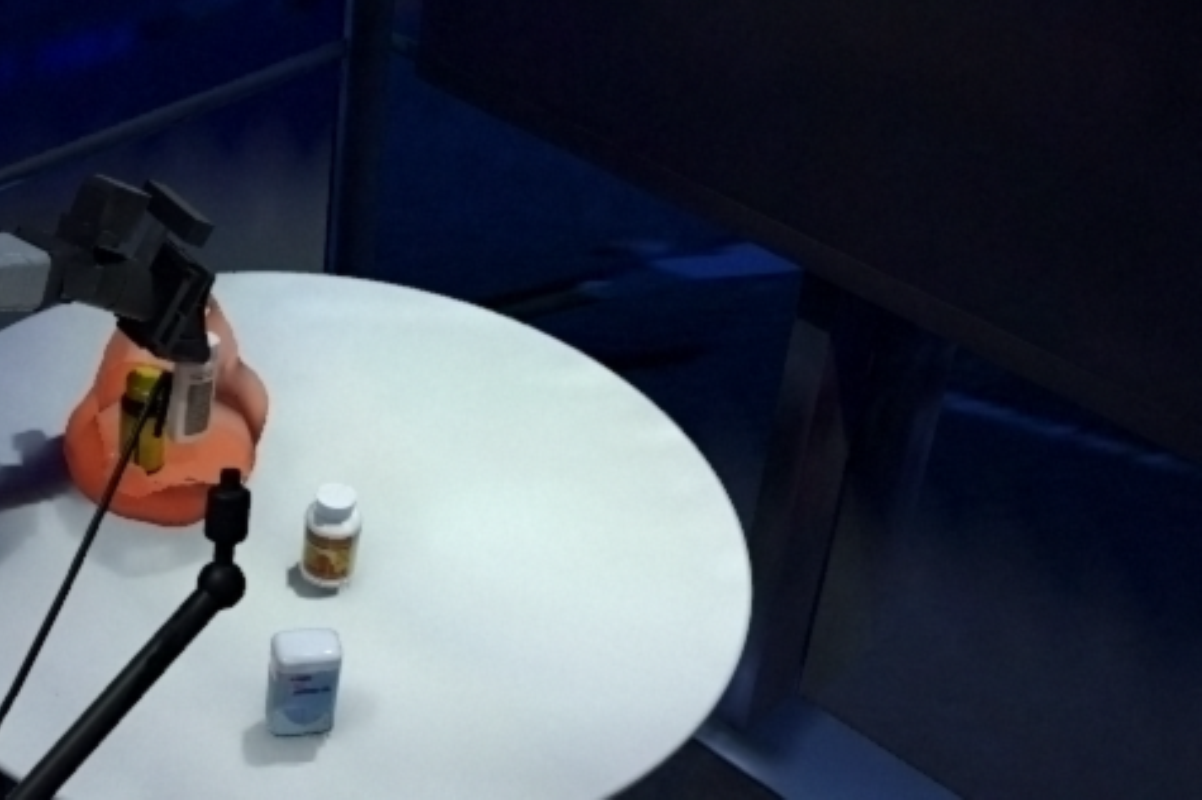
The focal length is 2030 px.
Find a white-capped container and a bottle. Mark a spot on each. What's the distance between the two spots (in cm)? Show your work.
White-capped container: at (304, 707), depth: about 178.3 cm
Bottle: at (337, 563), depth: about 196.3 cm
Gap across the image: about 9.7 cm
Depth gap = 196.3 - 178.3 = 18.0 cm
Straight-line distance = sqrt(gap across the image^2 + depth gap^2) = sqrt(9.7^2 + 18.0^2) = 20.4 cm
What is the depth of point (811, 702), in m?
3.385
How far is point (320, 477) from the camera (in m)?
2.130
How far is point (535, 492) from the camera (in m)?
2.145
